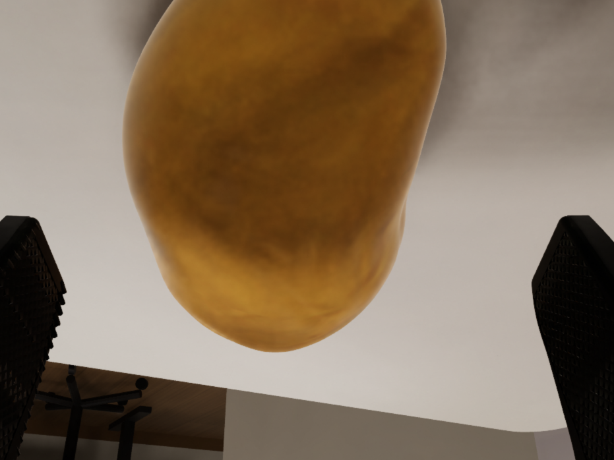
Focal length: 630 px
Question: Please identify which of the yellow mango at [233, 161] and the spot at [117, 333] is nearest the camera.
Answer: The yellow mango at [233, 161]

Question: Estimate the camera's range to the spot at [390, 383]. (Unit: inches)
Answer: About 15.3 inches

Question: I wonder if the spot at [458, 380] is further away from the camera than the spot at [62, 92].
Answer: Yep

